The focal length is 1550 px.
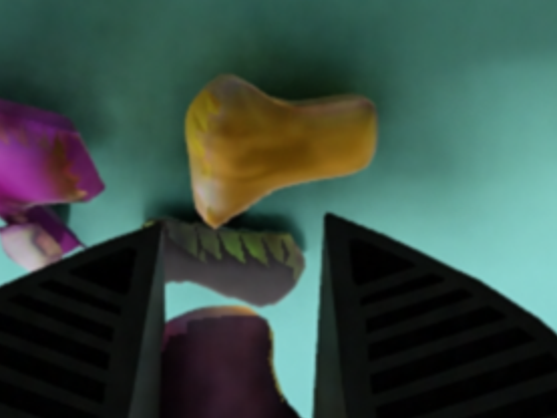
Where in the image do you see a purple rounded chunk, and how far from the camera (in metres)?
(230, 404), 0.115 metres

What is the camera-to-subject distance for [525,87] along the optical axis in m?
0.163

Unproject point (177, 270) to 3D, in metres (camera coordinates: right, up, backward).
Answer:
(-0.011, -0.007, -0.169)

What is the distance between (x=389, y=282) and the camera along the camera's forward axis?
0.105 m

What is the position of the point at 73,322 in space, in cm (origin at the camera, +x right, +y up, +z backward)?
(-1.4, -0.8, -10.4)

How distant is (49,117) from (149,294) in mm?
52

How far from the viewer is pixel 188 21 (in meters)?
0.159

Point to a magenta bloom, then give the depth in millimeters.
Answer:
(13, 179), 156 millimeters

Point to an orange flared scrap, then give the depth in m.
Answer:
[232,177], 0.155 m

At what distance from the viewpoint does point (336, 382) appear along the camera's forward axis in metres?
0.100

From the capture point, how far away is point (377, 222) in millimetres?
173

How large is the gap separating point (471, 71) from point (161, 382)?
0.202ft

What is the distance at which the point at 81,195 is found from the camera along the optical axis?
158mm

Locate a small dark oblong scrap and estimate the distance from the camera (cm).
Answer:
[256,280], 17.0 cm

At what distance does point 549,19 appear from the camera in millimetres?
159

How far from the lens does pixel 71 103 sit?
0.164 m
